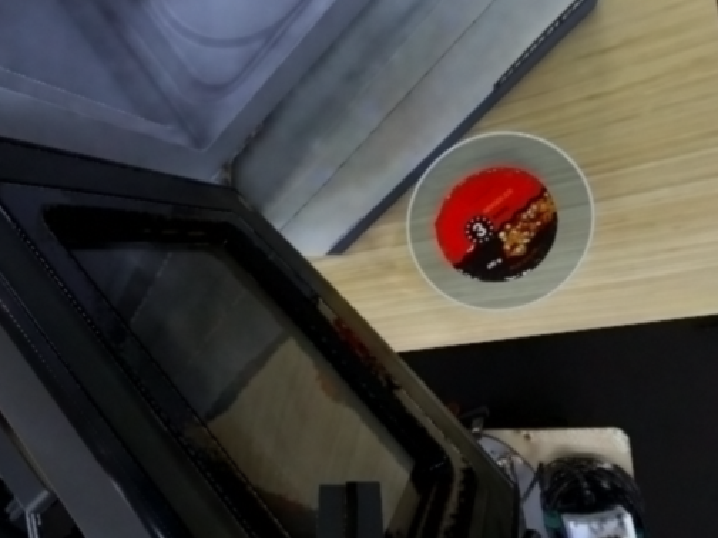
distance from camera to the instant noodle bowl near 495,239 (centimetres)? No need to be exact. 55 cm
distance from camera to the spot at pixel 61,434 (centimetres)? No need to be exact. 14 cm
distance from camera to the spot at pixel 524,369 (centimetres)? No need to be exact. 137 cm
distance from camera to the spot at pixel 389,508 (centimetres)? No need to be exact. 24 cm
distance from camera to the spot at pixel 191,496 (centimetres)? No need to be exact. 14 cm
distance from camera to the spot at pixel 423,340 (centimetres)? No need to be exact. 67 cm
